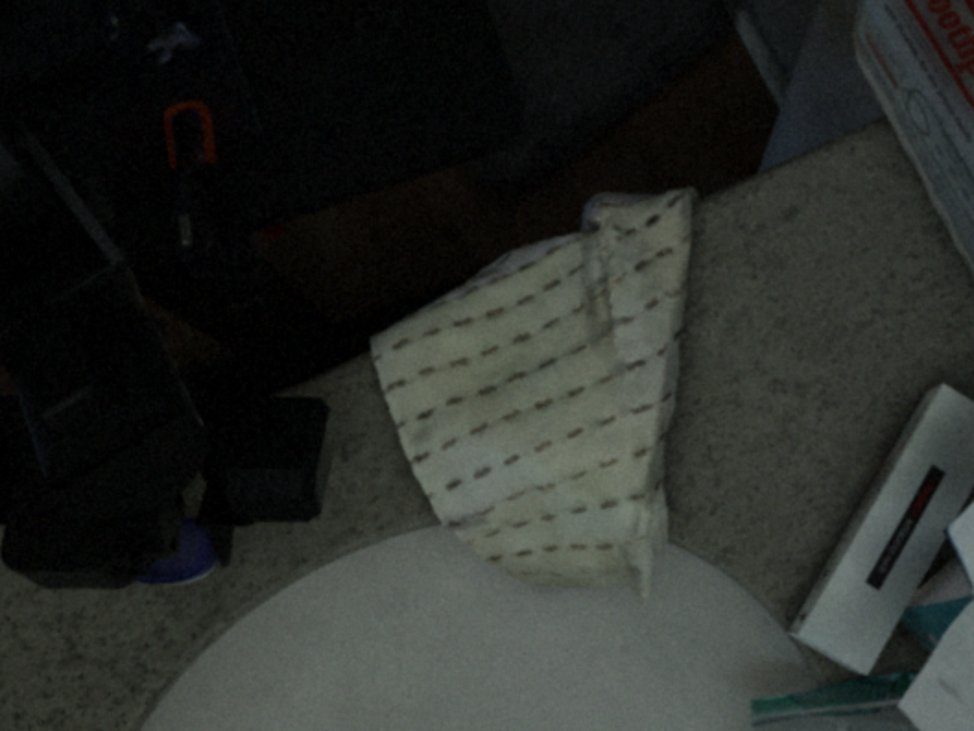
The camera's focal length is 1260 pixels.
The length of the small white box at [899, 562] is what? Round it. Tell me briefly. -> Tip to tip, the small white box at [899, 562] measures about 15 centimeters.
For a two-finger grasp, how wide is the small white box at [899, 562]? Round it. Tell me briefly. -> To grasp the small white box at [899, 562], the gripper must open about 5 centimeters.
Find the depth of the cream patterned towel at [495, 359]. Round it. Tell me briefly. -> The z-distance from the camera to the cream patterned towel at [495, 359] is 70 centimeters.
What's the depth to the small white box at [899, 562]? Round it. Tell me briefly. -> The depth of the small white box at [899, 562] is 65 centimeters.
